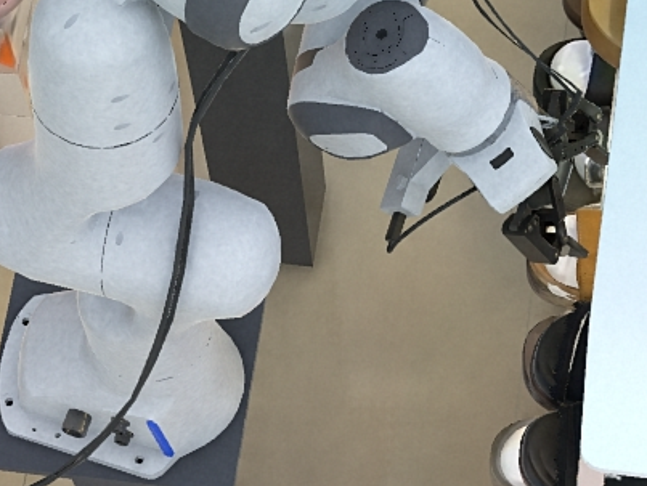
distance between point 198,226 and point 113,145 (cm): 16
3D dist point 162,141 to point 219,124 (cm): 112
measured depth of point 219,124 (cm): 316
measured depth of point 500,178 (cm): 228
distance from camera to point 220,292 (cm): 214
point 270,121 depth (from camera) (cm): 313
point 162,141 depth estimate (cm): 203
depth reading for point 198,226 (cm): 214
